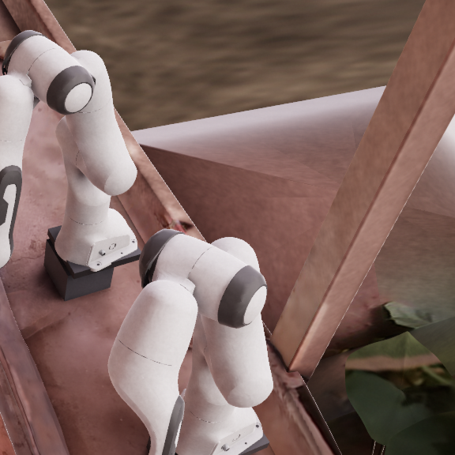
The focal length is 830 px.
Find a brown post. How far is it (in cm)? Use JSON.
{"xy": [403, 138], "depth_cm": 147.4}
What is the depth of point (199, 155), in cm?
274.4
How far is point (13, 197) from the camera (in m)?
1.72
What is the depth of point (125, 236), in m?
2.19
